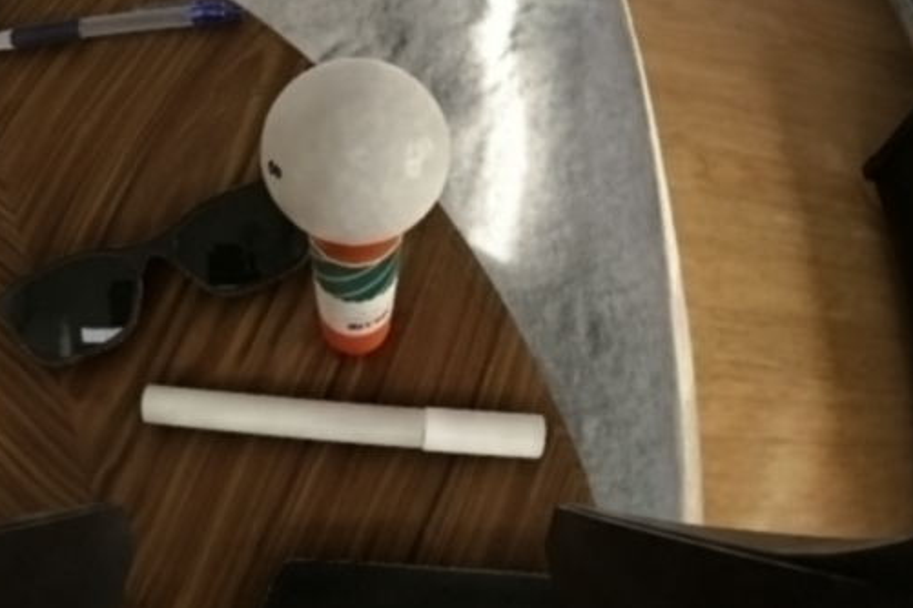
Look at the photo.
- For my lab report, what is the width of the white ball seen at <339, 172>?
- About 40 mm
- Which is farther from the spot the photo was taken from, the pen seen at <141, 20> or the white marker seen at <312, 419>?
- The pen
- Let me know the depth of the white ball seen at <339, 172>.
- About 133 mm
